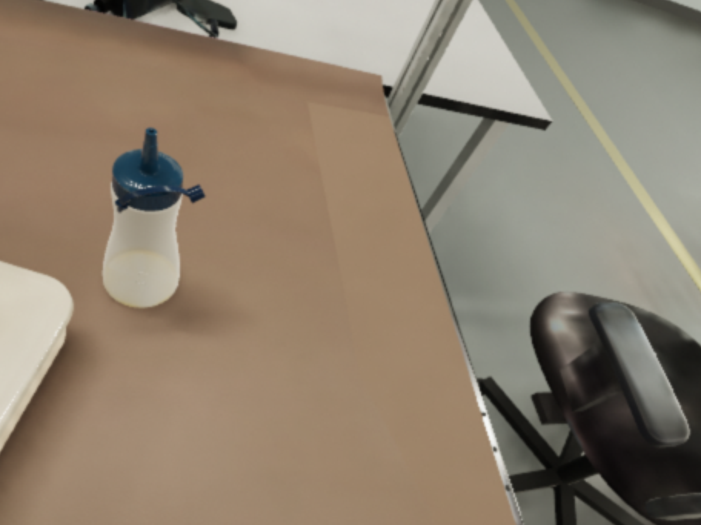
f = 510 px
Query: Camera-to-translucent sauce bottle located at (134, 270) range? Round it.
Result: ~46 centimetres
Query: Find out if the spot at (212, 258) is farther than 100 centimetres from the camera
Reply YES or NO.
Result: NO
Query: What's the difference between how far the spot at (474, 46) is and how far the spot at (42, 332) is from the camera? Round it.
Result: ~81 centimetres
